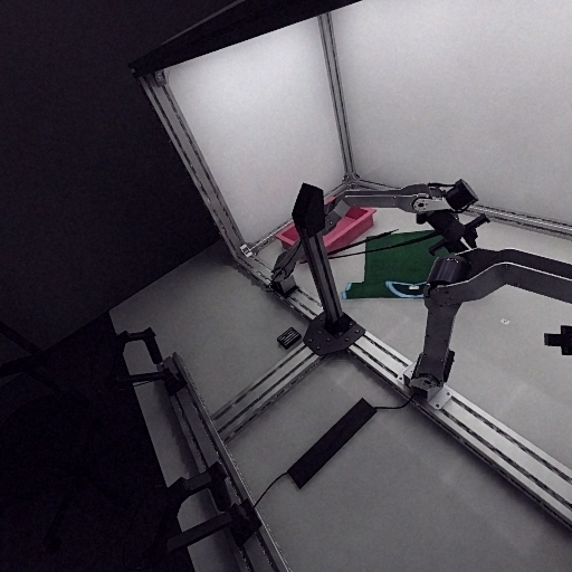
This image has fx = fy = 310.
- line length the point at (x=63, y=431) to the point at (x=158, y=394) (meters): 0.73
- the point at (x=63, y=431) camera distance (meters): 1.37
- closer to camera (the point at (x=122, y=305) vs the point at (x=356, y=320)): point at (x=356, y=320)
- the point at (x=217, y=67) z-depth (meters): 1.09
- shallower of the point at (x=261, y=413) and the point at (x=158, y=394): point at (x=261, y=413)
- the point at (x=293, y=413)–the point at (x=261, y=413) distance (meters): 0.09
